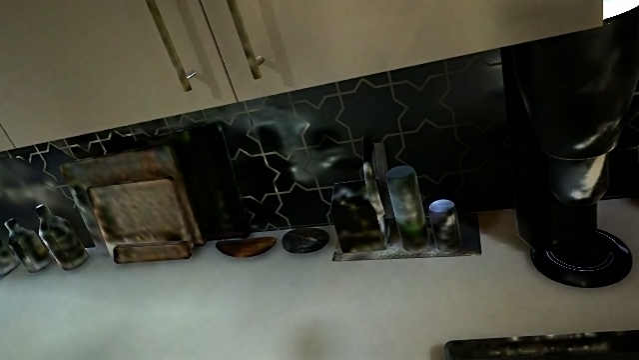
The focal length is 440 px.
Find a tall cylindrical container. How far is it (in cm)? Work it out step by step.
Pixel: (418, 233)
Opposite edges: (398, 166), (416, 251)
Apparent size = √((416 − 398)² + (251 − 166)²) = 87 px
Actual size ≈ 18.3 cm
Depth = focal length × actual size ÷ apparent size = 440 × 18.3 ÷ 87 = 92.6 cm
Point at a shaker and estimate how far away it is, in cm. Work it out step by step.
Pixel: (437, 214)
Opposite edges: (440, 200), (449, 251)
Apparent size = √((449 − 440)² + (251 − 200)²) = 52 px
Actual size ≈ 10.4 cm
Depth = focal length × actual size ÷ apparent size = 440 × 10.4 ÷ 52 = 88.0 cm
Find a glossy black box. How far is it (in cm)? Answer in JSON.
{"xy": [359, 225], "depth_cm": 92.8}
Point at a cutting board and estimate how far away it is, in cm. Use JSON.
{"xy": [84, 175], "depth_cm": 114.1}
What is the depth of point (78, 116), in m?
0.681
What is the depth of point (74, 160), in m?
1.186
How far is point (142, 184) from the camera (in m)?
1.077
